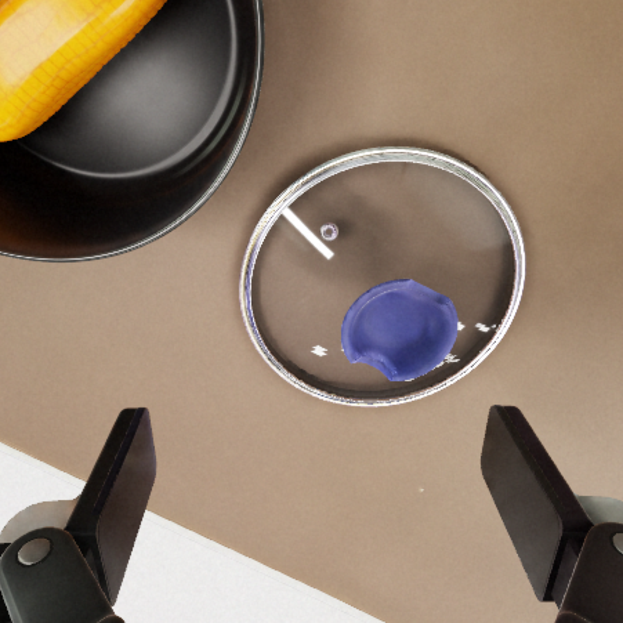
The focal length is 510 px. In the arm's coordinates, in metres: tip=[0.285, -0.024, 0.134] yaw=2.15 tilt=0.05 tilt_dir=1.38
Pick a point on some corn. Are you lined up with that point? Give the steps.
Corn: at (6, 62)
Going straight down, the gripper lands at: (295, 224)
Offset right in the picture ~ -0.124 m
Offset up in the picture ~ 0.082 m
Picture right, in the arm's axes = (cos(yaw), sin(yaw)) = (cos(2.15), sin(2.15)) = (-0.547, 0.837)
Picture up, in the arm's axes = (-sin(yaw), cos(yaw)) = (-0.837, -0.547)
Move = offset right * picture right + offset up * picture up = -0.124 * (-0.547, 0.837) + 0.082 * (-0.837, -0.547) = (-0.001, -0.149) m
New position = tip + move = (0.285, -0.024) + (-0.001, -0.149) = (0.284, -0.173) m
Length of the move = sqrt((-0.001)**2 + (-0.149)**2) = 0.149 m
Lined up (within 0.02 m)? 0.149 >= 0.02, so no
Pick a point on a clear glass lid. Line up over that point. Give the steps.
Clear glass lid: at (341, 278)
Going straight down, the gripper lands at: (295, 224)
Offset right in the picture ~ 0.025 m
Offset up in the picture ~ -0.028 m
Picture right, in the arm's axes = (cos(yaw), sin(yaw)) = (cos(2.15), sin(2.15)) = (-0.547, 0.837)
Picture up, in the arm's axes = (-sin(yaw), cos(yaw)) = (-0.837, -0.547)
Move = offset right * picture right + offset up * picture up = 0.025 * (-0.547, 0.837) + (-0.028) * (-0.837, -0.547) = (0.010, 0.036) m
New position = tip + move = (0.285, -0.024) + (0.010, 0.036) = (0.295, 0.012) m
Length of the move = sqrt(0.010**2 + 0.036**2) = 0.037 m
Already lined up (within 0.02 m)? 0.037 >= 0.02, so no
